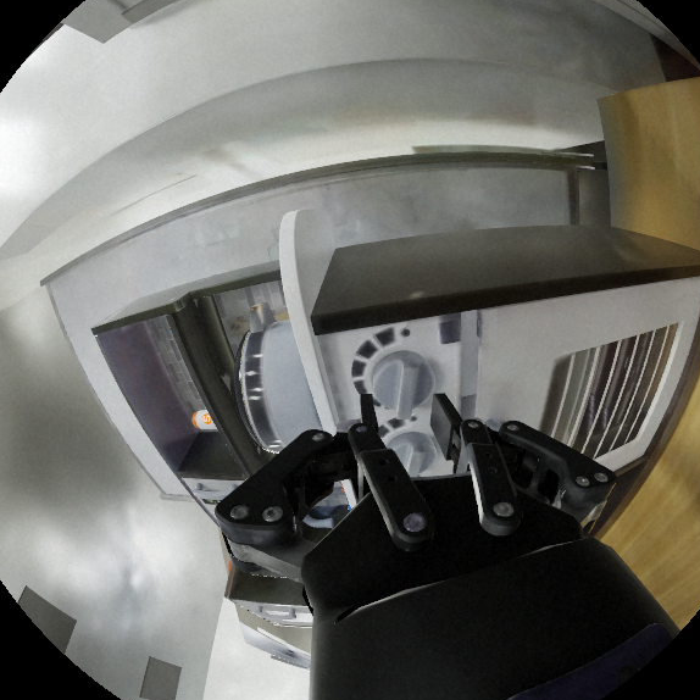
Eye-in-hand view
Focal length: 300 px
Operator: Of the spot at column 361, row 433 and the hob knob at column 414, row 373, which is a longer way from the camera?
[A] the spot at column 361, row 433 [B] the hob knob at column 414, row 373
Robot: [B]
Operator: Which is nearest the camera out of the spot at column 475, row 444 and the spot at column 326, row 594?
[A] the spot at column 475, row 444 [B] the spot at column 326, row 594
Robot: [B]
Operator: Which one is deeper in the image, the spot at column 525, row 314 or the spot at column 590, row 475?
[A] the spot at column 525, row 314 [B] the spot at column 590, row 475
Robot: [A]
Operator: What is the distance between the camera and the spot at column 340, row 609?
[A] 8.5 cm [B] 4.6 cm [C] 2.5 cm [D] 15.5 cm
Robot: [B]
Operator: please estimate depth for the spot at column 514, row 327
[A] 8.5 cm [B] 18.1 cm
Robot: [B]
